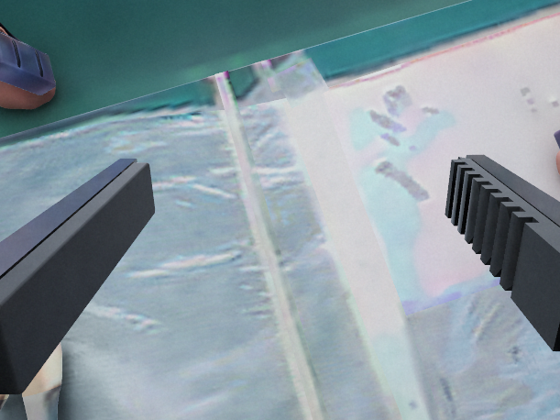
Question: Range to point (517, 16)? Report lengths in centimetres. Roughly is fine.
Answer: Approx. 34cm

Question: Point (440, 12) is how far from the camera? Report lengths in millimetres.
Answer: Approx. 339mm

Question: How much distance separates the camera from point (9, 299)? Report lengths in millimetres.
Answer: Approx. 49mm

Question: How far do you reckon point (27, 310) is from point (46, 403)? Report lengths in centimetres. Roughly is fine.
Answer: Approx. 27cm

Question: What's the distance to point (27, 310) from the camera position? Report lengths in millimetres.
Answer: Approx. 53mm

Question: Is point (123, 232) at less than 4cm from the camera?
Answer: No

